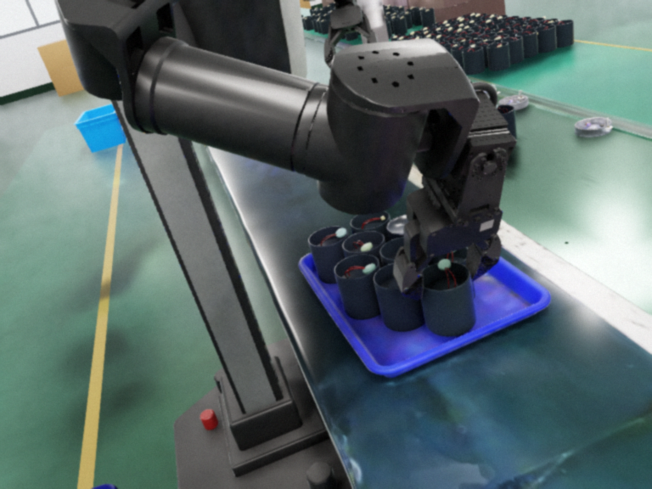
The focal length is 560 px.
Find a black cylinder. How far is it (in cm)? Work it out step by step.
Position in the image: (446, 320)
Endpoints: (442, 259), (452, 336)
Size in pixels = √((452 − 442)² + (336 − 259)²) = 78 px
Actual size ≈ 9.3 cm
Distance from the camera = focal length × actual size ÷ size in pixels = 560 × 9.3 ÷ 78 = 66.8 cm
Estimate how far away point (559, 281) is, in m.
0.748
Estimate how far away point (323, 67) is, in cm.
238.6
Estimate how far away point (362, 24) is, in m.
1.425
